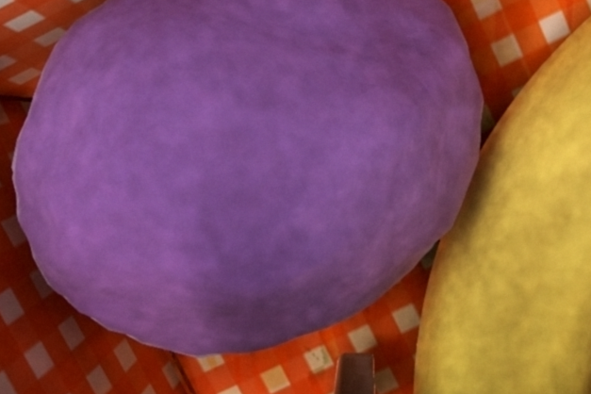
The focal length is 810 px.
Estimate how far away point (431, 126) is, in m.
0.121
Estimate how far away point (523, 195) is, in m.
0.140
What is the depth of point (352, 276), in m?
0.122
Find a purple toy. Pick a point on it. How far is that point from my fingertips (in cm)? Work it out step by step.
Where the fingertips would meet: pixel (507, 391), depth ≈ 16.8 cm
Purple toy: pixel (327, 83), depth ≈ 11.4 cm
Forward = object depth - fingertip depth = 11.4 - 16.8 = -5.4 cm
Right of the fingertips ≈ -3.6 cm
Down from the fingertips ≈ -5.7 cm
Distance = sqrt(forward^2 + right^2 + down^2) = sqrt((-5.4)^2 + (-3.6)^2 + (-5.7)^2) = 8.6 cm
